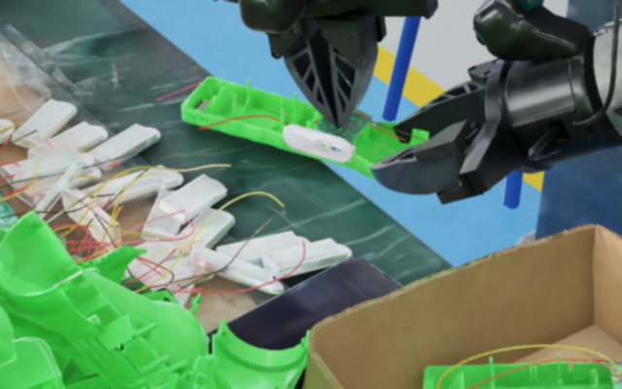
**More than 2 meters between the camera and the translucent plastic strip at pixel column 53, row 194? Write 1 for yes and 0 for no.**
0

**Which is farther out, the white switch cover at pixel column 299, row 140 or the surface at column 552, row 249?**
It's the white switch cover at pixel column 299, row 140.

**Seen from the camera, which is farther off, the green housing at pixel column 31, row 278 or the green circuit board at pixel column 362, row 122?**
It's the green circuit board.

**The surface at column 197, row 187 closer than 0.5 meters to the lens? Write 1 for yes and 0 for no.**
0

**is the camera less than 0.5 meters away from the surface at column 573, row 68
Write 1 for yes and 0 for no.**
0

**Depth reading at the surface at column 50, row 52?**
The camera is 1.158 meters from the surface at column 50, row 52.

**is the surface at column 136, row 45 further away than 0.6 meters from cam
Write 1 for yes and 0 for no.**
1

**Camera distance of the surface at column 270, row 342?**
I'd estimate 0.890 meters.

